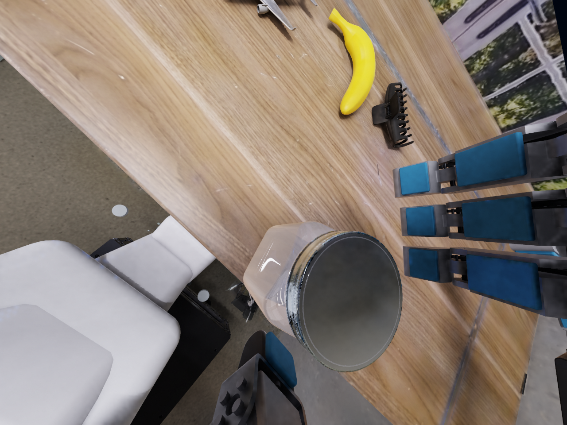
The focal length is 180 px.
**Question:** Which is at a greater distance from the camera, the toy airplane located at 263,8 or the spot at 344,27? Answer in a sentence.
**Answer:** The spot at 344,27 is farther.

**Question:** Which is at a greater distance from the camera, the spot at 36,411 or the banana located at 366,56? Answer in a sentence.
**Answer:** The banana located at 366,56 is farther.

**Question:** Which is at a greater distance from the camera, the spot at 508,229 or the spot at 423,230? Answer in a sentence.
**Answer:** The spot at 423,230 is farther.

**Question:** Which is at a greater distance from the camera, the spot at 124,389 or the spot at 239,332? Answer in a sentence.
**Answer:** The spot at 239,332 is farther.

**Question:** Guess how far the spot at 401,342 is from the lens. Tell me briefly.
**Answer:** Looks like 29.7 cm.

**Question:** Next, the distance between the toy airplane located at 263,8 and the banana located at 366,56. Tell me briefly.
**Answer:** Somewhere around 16.9 cm.

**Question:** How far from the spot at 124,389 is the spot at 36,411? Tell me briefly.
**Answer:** Around 9.0 cm.

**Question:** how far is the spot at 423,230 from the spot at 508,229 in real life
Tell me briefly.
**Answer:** approx 4.6 cm

